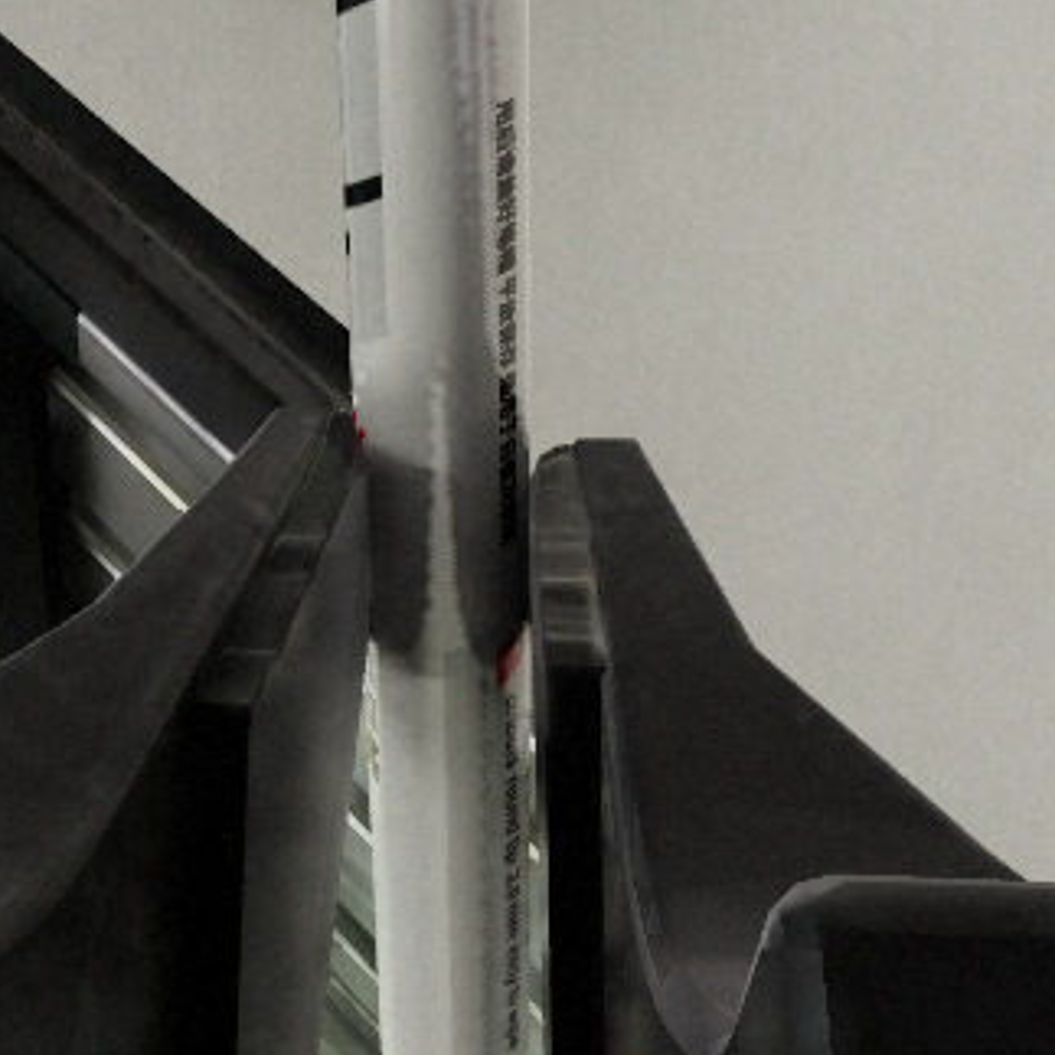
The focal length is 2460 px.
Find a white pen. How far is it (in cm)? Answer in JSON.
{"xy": [432, 318], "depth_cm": 13.5}
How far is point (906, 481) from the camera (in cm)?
22.6
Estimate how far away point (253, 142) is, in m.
0.301
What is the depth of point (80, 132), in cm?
39.4
